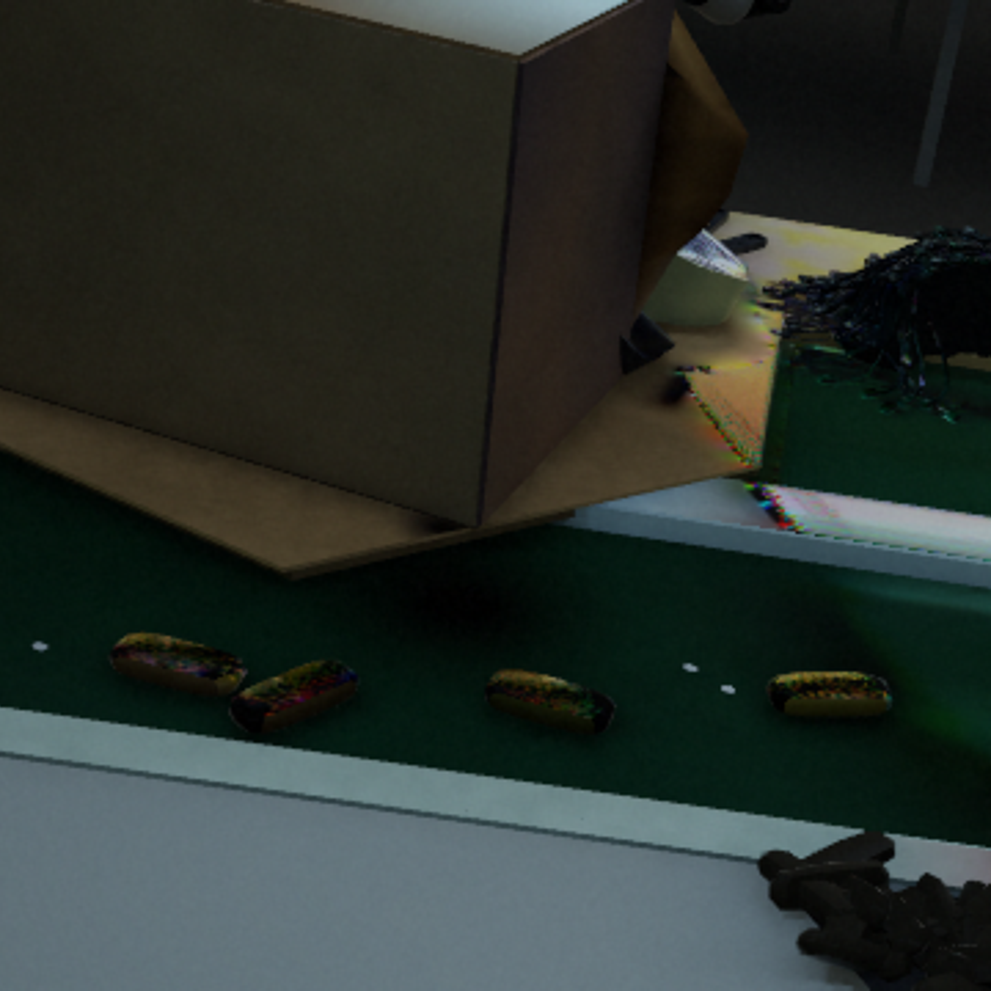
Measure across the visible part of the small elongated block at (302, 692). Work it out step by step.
Actual size ~ 9.1 cm
Endpoints: (236, 720), (352, 671)
Size in the image = sqrt((352 - 236)**2 + (720 - 671)**2) = 126 px
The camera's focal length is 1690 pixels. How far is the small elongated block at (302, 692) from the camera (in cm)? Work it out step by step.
Depth = focal length * actual size / size in the image = 1690 * 9.1 / 126 = 122.1 cm
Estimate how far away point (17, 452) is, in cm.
138.7
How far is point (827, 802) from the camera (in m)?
1.182
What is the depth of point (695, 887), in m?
1.073
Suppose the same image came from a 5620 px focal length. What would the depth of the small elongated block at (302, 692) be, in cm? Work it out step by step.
Depth = focal length * actual size / size in the image = 5620 * 9.1 / 126 = 405.9 cm
